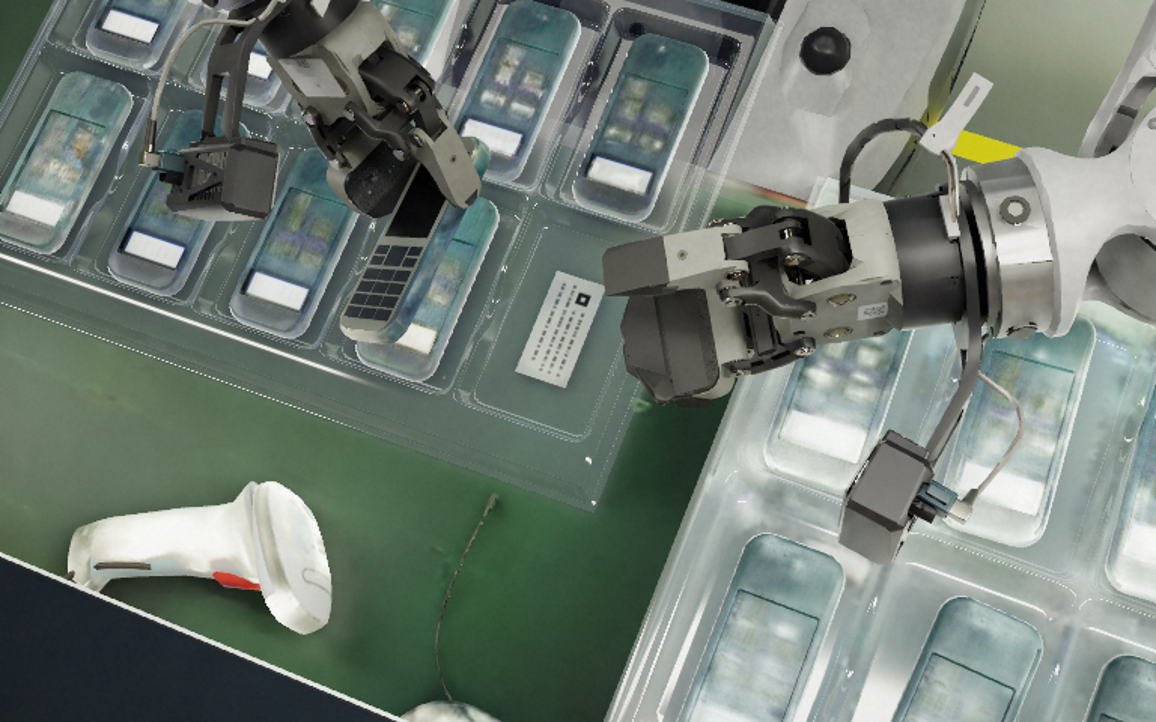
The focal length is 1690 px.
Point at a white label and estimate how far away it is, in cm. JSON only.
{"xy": [566, 340], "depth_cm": 104.9}
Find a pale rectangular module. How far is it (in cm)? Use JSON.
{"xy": [765, 599], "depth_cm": 83.8}
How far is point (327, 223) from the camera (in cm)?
108.6
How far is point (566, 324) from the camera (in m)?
1.053
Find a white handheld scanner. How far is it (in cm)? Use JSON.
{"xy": [231, 551], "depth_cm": 98.9}
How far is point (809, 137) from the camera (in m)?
1.584
